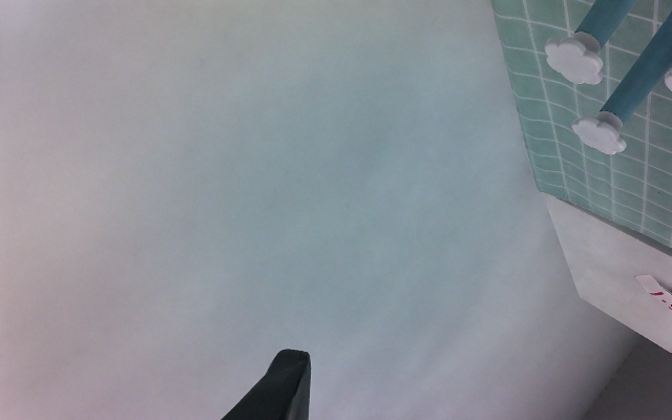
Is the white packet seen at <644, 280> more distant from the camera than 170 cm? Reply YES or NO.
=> NO
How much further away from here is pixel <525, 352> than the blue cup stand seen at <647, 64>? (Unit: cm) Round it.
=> Close to 120 cm.
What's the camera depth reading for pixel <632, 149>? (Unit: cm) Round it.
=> Looks like 62 cm.
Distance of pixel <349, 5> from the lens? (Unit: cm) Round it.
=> About 43 cm from the camera.
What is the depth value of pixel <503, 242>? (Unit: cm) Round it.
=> Roughly 95 cm from the viewpoint.
